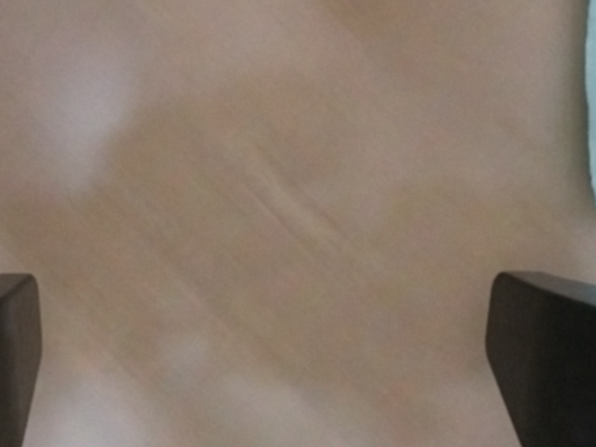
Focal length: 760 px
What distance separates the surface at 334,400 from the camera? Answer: Roughly 127 mm.
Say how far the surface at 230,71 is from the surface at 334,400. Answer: Roughly 57 mm.
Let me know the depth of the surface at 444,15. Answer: Roughly 123 mm.
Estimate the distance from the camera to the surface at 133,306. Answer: Roughly 124 mm.
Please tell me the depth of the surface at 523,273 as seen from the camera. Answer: Roughly 86 mm.
